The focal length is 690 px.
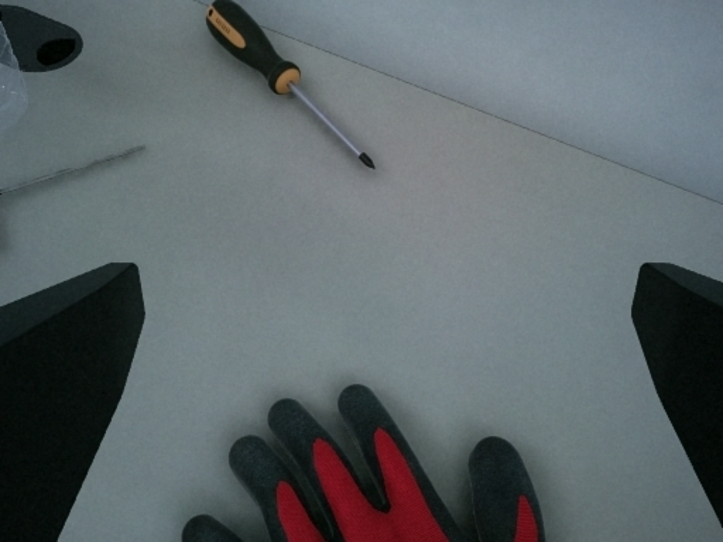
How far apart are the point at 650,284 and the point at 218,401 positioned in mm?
302

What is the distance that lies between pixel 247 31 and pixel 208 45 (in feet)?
0.159

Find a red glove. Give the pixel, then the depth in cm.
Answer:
[384,462], 32.7 cm

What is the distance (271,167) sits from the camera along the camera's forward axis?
47.7 centimetres

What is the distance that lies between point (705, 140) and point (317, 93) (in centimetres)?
28.0

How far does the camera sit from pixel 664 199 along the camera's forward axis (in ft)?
1.623

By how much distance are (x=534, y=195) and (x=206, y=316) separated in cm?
24.1

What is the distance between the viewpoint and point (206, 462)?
35.4 centimetres

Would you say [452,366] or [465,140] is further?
[465,140]

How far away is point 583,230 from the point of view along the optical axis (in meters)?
0.470

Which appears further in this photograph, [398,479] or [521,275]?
[521,275]

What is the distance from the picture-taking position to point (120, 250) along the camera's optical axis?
1.395ft

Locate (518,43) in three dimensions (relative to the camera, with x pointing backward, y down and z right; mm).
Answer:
(-484, -160, 111)

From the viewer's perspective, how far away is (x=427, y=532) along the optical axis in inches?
12.32

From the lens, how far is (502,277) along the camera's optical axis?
1.446ft

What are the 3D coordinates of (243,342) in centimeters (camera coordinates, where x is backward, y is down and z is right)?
(-39.6, 4.1, -6.8)

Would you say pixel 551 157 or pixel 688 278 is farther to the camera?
pixel 551 157

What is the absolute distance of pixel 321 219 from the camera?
1.491 feet
